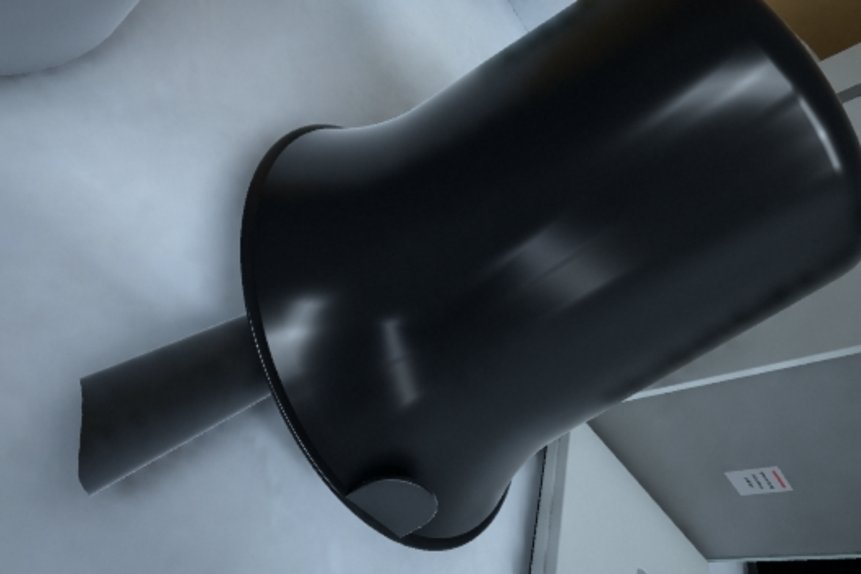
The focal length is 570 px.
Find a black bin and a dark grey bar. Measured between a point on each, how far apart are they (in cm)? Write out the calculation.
Black bin: pixel (489, 264), depth ≈ 16.0 cm
Dark grey bar: pixel (142, 403), depth ≈ 13.3 cm
Difference across the image ≈ 9.0 cm
Depth difference = 16.0 - 13.3 = 2.7 cm
Distance = √(difference across the image² + depth difference²) = √(9.0² + 2.7²) = 9.4 cm
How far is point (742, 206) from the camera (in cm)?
15.0
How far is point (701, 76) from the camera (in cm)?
14.9
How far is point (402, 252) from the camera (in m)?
0.167
